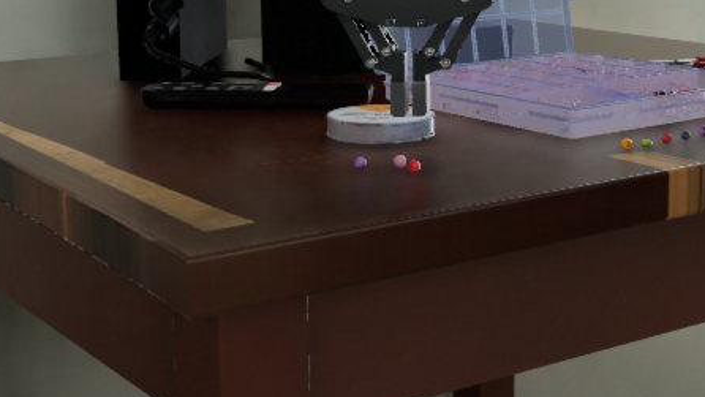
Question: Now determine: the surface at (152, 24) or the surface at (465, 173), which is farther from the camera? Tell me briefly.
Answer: The surface at (152, 24) is the more distant one.

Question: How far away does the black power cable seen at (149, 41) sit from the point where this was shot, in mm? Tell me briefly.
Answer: That's 1037 mm.

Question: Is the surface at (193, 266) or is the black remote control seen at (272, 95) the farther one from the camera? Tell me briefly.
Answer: Farther: the black remote control seen at (272, 95)

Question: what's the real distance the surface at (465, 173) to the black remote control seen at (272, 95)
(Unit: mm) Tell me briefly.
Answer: Roughly 234 mm.

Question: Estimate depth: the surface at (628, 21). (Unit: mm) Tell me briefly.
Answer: The surface at (628, 21) sits about 1637 mm away.

